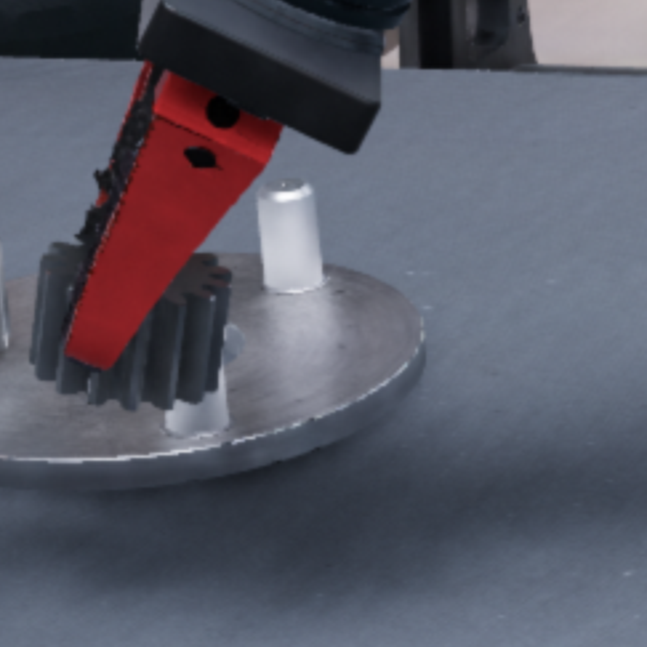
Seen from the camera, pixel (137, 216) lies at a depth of 1066 millimeters.
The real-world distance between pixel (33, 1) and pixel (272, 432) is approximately 1596 millimeters.
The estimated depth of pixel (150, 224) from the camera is 1067 millimeters.
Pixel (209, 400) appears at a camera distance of 1163 millimeters.
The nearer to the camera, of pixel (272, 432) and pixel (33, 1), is pixel (272, 432).
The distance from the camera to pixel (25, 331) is 1240 millimeters.
